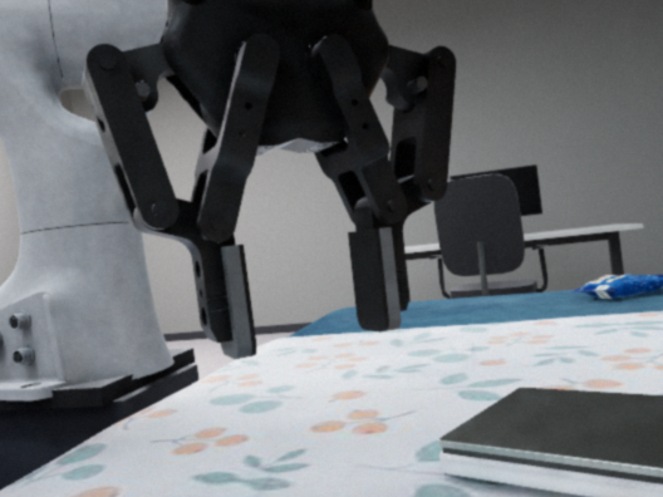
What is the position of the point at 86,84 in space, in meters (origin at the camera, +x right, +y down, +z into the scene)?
(-0.080, -0.053, 0.201)

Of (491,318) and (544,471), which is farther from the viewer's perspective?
(491,318)

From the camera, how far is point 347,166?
0.232m

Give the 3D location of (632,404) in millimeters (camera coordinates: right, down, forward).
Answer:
(141, 73, 308)

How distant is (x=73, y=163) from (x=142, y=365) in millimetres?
189

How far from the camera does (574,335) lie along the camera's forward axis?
1.916 feet

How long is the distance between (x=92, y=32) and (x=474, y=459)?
0.483 metres

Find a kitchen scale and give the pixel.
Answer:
[546, 429]

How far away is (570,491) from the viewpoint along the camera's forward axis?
0.828 feet

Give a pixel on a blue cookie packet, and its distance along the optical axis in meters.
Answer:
(612,289), 0.780 meters

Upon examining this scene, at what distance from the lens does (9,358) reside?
1.806 ft

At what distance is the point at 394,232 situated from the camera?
0.236 m

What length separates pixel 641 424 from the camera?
27.9 cm

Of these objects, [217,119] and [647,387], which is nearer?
[217,119]

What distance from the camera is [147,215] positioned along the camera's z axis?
19.3cm

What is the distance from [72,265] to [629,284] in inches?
25.24

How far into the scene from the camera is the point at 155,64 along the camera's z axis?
0.203 metres

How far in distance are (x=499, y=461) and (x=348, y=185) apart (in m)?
0.132

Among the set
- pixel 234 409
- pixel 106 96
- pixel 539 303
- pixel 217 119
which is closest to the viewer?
pixel 106 96
